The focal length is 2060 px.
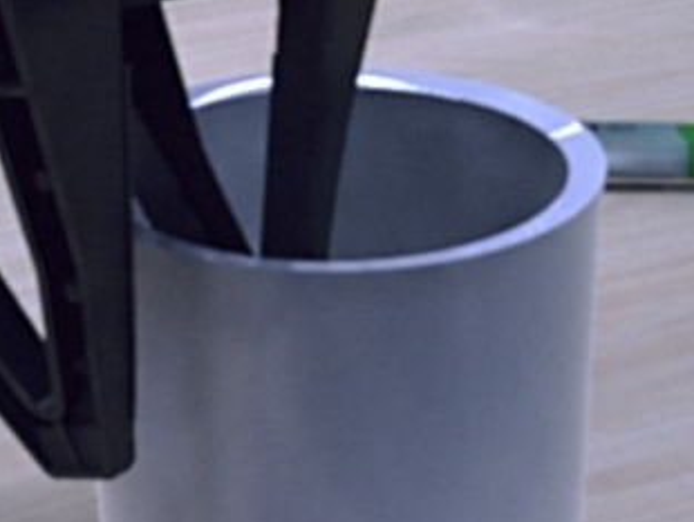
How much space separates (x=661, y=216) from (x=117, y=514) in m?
0.249

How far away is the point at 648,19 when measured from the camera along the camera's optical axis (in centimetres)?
69.6

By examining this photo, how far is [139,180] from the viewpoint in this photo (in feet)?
1.062

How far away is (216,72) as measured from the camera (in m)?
0.652

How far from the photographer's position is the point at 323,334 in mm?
296

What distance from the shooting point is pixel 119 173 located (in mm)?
264

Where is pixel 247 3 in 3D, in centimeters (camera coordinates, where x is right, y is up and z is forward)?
(-3.5, 8.9, 71.8)

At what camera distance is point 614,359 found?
18.54 inches

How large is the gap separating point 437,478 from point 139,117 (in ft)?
0.237

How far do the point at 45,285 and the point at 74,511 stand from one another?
0.497 feet

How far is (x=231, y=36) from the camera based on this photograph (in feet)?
2.246

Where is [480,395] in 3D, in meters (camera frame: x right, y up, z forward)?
(0.020, -0.020, 0.307)

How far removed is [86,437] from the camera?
11.17 inches

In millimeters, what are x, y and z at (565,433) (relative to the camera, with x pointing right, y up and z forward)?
(35, -27, 326)

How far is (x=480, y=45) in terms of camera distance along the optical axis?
67.3 centimetres
